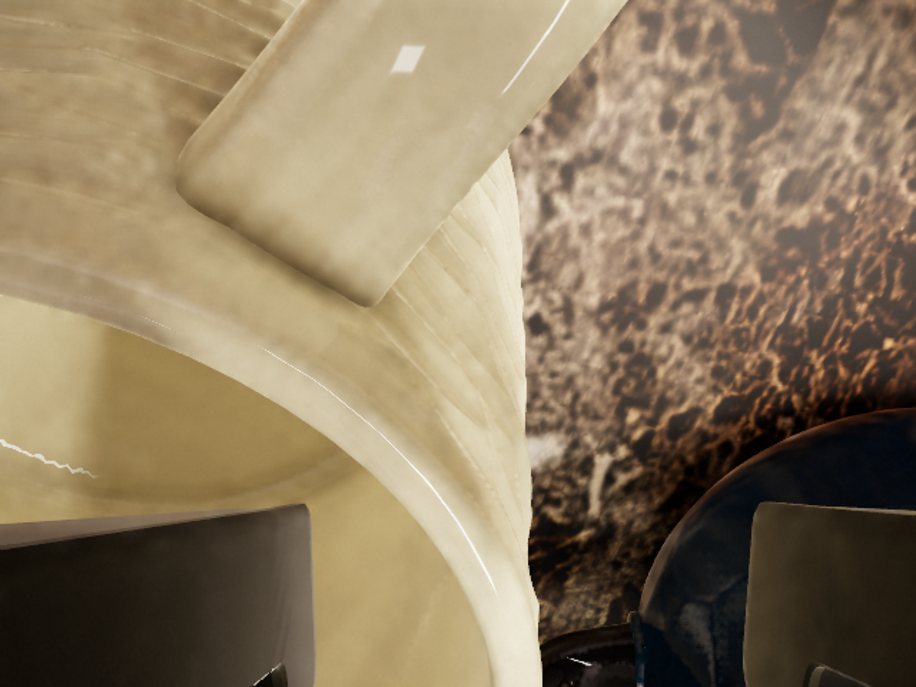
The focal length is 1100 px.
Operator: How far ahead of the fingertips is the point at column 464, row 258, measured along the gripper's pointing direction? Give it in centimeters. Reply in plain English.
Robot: Along the tool axis, the point at column 464, row 258 sits beyond the tool tip by 2cm.
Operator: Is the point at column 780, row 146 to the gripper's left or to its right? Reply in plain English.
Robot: To reach the point at column 780, row 146, the hand has to go right.
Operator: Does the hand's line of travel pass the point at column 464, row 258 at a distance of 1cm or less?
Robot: no
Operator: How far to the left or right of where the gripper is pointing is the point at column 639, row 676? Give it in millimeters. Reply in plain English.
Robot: The horizontal offset in the image from the tool tip to the point at column 639, row 676 is 25mm right.
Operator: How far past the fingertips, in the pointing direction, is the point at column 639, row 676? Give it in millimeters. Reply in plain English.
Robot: The approach depth from the fingertips to the point at column 639, row 676 is about 87mm.
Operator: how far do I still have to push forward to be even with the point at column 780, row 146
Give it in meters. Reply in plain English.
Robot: Moving straight along its axis, the tool tip reaches the level of the point at column 780, row 146 after 0.08m.
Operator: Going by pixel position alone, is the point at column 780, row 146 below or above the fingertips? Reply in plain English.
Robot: The point at column 780, row 146 appears above the fingertips in the photo.
